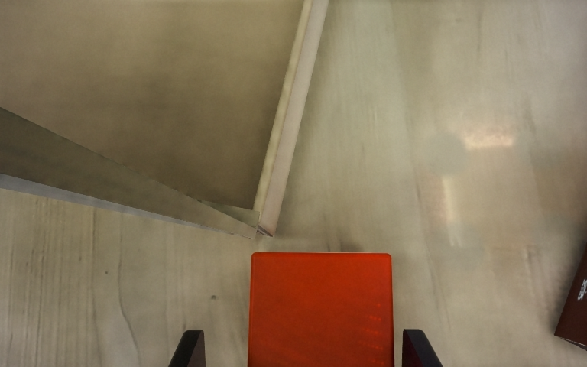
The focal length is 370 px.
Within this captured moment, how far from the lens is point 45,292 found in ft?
0.619

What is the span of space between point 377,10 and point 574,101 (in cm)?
11.7

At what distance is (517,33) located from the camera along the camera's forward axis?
0.209 metres

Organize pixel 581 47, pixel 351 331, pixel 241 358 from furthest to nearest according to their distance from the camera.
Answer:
pixel 581 47 → pixel 241 358 → pixel 351 331

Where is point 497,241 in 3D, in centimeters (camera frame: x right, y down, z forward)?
(10.3, 2.9, 18.7)

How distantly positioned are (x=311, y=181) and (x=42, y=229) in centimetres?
14.3

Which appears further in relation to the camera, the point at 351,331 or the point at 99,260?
the point at 99,260

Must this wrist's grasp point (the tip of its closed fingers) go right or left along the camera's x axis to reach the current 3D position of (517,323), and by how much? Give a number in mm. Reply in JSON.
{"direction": "right", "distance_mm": 104}

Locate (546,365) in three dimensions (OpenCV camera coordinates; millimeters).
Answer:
(119, 86, 176)

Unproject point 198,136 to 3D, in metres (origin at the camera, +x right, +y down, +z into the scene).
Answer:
(-0.050, -0.025, 0.196)

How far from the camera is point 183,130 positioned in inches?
7.76

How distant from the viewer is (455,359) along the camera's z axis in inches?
6.99

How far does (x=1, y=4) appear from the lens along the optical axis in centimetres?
21.3

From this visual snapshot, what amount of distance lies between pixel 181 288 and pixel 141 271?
0.074 feet

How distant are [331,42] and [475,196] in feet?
0.373

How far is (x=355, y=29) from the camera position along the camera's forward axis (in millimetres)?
212

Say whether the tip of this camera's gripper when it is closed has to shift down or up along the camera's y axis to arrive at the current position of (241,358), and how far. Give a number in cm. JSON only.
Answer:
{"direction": "down", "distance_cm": 2.4}

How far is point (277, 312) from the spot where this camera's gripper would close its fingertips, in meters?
0.020

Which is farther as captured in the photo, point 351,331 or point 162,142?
point 162,142

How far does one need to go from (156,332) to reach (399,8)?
0.713 ft

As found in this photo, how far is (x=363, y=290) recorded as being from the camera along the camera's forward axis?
13.4 centimetres

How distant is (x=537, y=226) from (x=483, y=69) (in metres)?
0.088

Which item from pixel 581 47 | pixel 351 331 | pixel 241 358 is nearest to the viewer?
pixel 351 331

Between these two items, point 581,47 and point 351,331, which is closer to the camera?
point 351,331

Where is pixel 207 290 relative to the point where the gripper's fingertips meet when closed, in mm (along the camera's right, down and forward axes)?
(-47, -8, 43)

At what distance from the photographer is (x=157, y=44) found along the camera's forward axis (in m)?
0.207

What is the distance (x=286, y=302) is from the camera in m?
0.135
